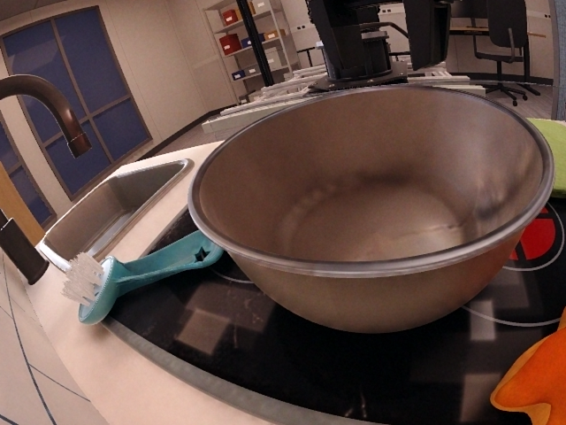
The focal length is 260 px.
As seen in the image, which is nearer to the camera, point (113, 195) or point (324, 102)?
point (324, 102)

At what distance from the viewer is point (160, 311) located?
4.01 inches

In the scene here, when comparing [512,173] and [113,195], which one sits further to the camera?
[113,195]

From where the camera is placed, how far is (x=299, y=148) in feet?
0.43

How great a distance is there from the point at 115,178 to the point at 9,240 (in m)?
0.23

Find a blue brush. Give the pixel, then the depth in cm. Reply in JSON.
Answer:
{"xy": [103, 290], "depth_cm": 9.6}

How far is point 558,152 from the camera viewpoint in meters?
0.09

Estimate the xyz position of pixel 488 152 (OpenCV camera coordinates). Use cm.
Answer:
(8.2, -2.4, 7.8)

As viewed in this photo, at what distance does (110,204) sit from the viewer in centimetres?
37.0

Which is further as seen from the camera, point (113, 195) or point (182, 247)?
point (113, 195)

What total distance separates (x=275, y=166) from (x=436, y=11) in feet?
0.40

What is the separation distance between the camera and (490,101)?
7.0 cm

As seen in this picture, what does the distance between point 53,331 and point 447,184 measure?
249 millimetres

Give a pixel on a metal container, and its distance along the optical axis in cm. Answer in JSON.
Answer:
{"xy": [347, 183], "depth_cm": 13.5}

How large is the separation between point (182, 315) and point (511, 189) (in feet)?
0.44

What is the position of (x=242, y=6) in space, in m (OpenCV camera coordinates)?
(-0.099, -0.507, 0.489)

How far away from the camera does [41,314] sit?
12.8 centimetres

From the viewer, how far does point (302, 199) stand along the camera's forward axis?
0.433ft

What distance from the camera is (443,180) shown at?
10.7cm
